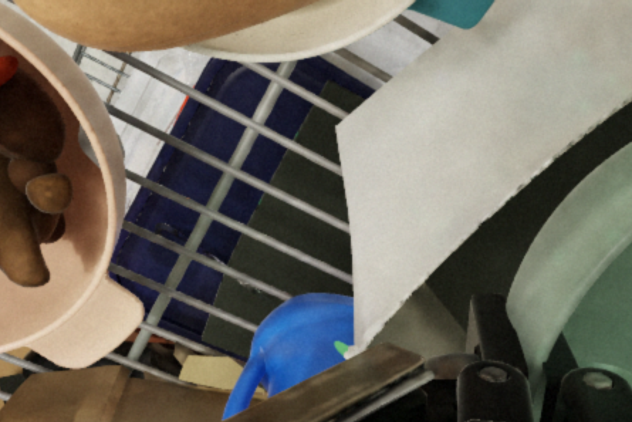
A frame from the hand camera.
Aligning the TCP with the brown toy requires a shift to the left.
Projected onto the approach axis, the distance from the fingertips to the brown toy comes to 62 mm.
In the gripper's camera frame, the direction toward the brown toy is up.
